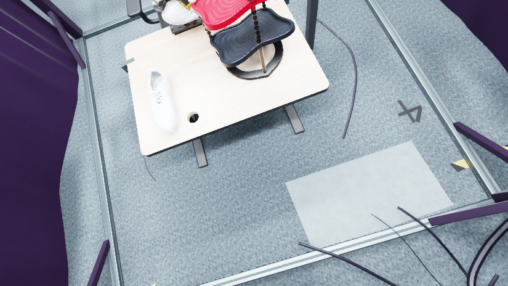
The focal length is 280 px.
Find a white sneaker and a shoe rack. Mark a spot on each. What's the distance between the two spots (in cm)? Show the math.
White sneaker: pixel (166, 123), depth ≈ 107.7 cm
Shoe rack: pixel (242, 35), depth ≈ 106.4 cm
Difference in the image plane ≈ 45.1 cm
Depth difference = 107.7 - 106.4 = 1.3 cm
Straight-line distance = √(difference in the image plane² + depth difference²) = √(45.1² + 1.3²) = 45.1 cm
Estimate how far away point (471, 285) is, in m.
1.17
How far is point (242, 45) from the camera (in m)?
1.00
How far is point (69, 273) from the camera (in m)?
1.58
